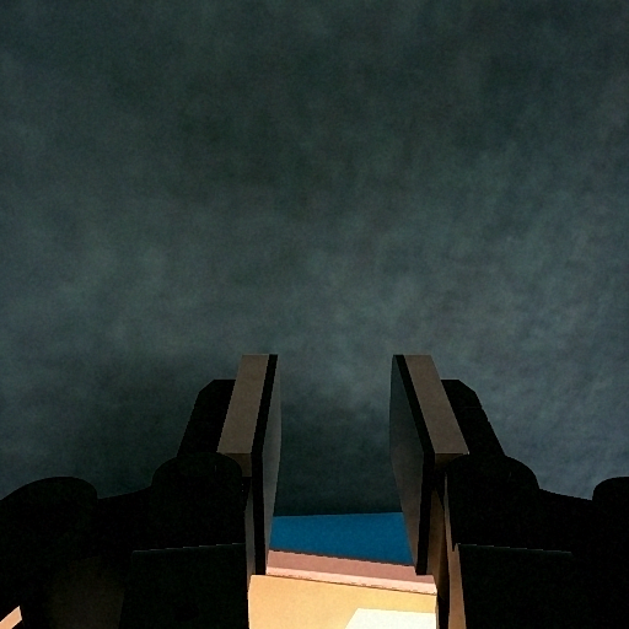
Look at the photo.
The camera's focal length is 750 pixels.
Q: Between the spot at (423, 398) and the spot at (187, 487), which is further from where the shot was taken? Format: JSON
A: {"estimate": "spot at (423, 398)"}
Q: Distance from the spot at (296, 528) to the spot at (197, 549) in centimeters? Round it. Format: JSON
A: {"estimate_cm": 18}
Q: what is distance of the spot at (541, 600) to the camera
[centimeters] Round it. Format: JSON
A: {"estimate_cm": 7}
Q: If I'm looking through this camera, how far away is the spot at (466, 585) in centimeters? Round it. Format: JSON
A: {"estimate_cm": 7}
Q: Work out how far the spot at (423, 398) is from the spot at (187, 487). [centimeters] Round it. Format: JSON
A: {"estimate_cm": 4}
Q: Compute the depth of the spot at (152, 584) in camera coordinates. [centimeters] Round it. Format: JSON
A: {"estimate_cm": 7}
